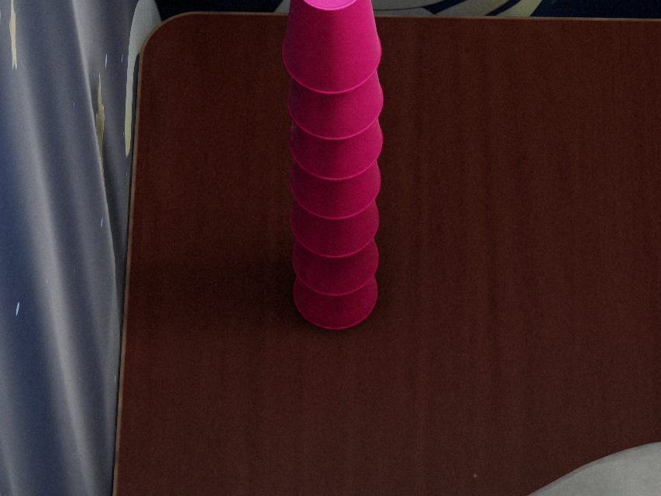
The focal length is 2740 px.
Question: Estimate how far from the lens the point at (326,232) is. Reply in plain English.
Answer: About 1.8 m.

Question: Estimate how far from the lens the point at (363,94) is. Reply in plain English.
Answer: About 1.7 m.

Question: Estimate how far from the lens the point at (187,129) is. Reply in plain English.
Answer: About 2.0 m.

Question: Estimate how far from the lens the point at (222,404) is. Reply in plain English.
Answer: About 1.9 m.

